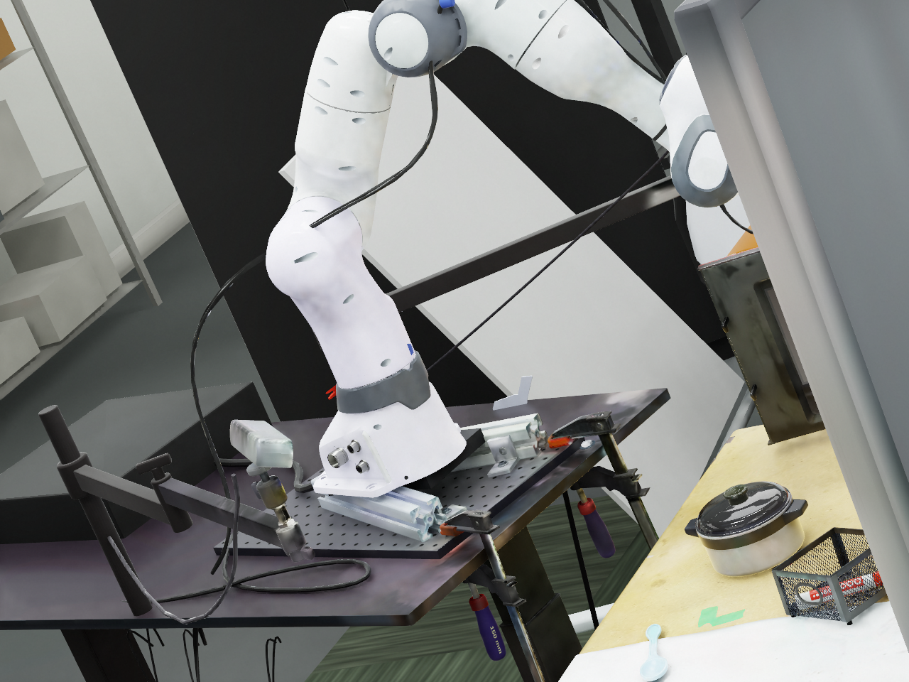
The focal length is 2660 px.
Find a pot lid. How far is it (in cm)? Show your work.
Location: (745, 501)
Endpoints: (695, 523), (789, 491)
Span in pixels = √((789 − 695)² + (523 − 491)²) = 99 px
Real span ≈ 12.2 cm
Depth = focal length × real span ÷ span in pixels = 2660 × 12.2 ÷ 99 = 327.8 cm
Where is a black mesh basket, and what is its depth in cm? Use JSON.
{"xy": [840, 599], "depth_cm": 299.5}
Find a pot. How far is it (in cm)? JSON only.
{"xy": [758, 555], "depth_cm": 322.2}
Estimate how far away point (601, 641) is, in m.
3.234
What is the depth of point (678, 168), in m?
3.198
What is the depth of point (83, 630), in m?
4.135
